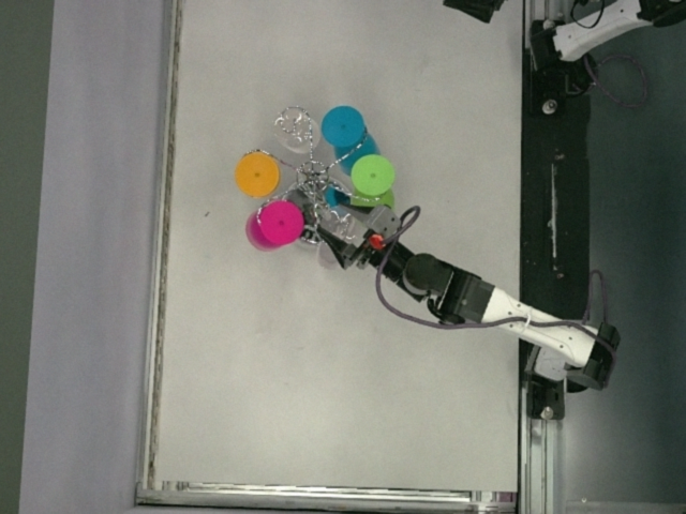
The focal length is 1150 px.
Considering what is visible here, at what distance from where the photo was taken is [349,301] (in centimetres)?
229.9

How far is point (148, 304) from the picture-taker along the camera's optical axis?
230.4 centimetres

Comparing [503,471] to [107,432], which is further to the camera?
[503,471]

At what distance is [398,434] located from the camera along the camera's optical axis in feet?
7.414

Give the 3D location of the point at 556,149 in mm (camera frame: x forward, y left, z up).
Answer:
(2343, -434, 219)

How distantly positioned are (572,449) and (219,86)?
3.338 ft

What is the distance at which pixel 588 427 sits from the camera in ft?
7.412

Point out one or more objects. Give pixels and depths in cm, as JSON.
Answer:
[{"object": "pink wine glass", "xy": [272, 232], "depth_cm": 197.0}, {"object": "yellow wine glass", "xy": [250, 169], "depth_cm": 198.4}, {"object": "silver wine glass rack", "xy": [315, 206], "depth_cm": 199.7}]

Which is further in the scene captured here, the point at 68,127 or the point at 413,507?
the point at 413,507

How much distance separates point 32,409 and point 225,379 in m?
0.881

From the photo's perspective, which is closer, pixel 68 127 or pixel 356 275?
pixel 68 127

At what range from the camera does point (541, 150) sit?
2.343 m

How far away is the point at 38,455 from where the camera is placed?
4.740 ft

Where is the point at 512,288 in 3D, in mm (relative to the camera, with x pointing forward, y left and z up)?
(2303, -339, -63)

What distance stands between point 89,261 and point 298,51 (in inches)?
32.73

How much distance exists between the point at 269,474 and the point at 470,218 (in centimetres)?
64.6

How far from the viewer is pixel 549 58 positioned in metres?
2.201

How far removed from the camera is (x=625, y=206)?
2.326 metres
